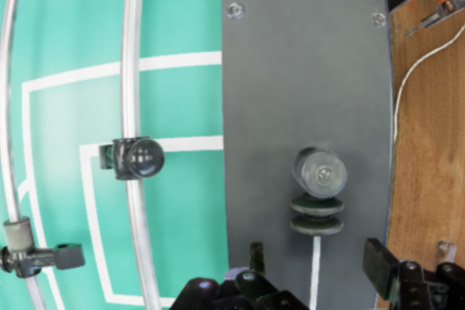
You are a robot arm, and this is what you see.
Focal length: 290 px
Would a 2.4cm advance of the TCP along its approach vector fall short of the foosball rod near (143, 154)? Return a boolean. true
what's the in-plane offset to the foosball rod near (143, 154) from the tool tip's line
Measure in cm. left: 11.3cm, up: 5.5cm
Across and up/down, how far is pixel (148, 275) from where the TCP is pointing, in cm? left: 12.7cm, down: 5.2cm
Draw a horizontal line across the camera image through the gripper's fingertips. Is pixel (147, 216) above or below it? above
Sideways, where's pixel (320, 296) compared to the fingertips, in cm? right: 1.5cm
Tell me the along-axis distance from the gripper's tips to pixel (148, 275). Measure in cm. approx. 5.5cm
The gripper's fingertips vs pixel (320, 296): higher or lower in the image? higher
